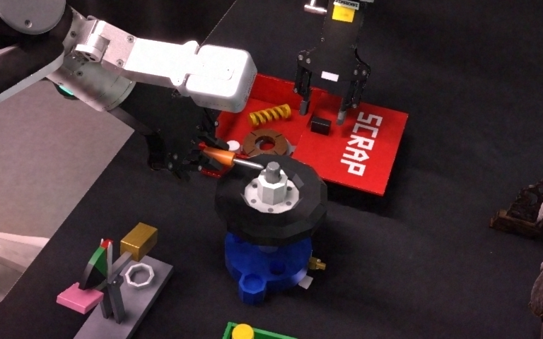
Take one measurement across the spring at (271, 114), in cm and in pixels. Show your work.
True size ~ 6.1 cm
Endpoints: (248, 121), (290, 110)
Apparent size = sqrt((290 - 248)**2 + (121 - 110)**2) = 43 px
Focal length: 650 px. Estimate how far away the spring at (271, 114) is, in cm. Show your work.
Depth = focal length * true size / apparent size = 650 * 6.1 / 43 = 92.2 cm
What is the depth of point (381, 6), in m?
1.148
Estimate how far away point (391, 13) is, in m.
1.132
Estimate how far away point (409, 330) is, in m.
0.699
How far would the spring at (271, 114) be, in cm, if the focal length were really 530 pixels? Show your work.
Depth = focal length * true size / apparent size = 530 * 6.1 / 43 = 75.2 cm
